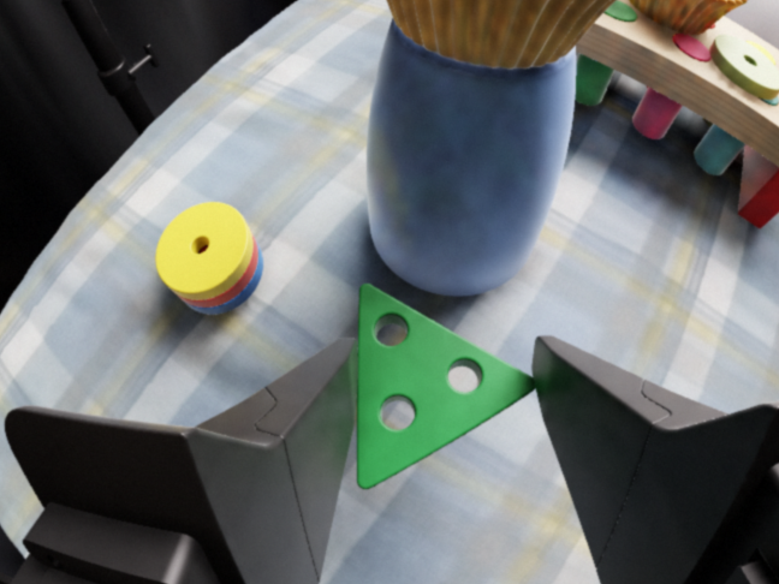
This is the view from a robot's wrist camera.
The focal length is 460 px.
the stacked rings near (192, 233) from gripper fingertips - 12.3 centimeters
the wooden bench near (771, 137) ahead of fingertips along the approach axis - 7.8 centimeters
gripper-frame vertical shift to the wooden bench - 6.5 centimeters up
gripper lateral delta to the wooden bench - 16.7 centimeters to the right
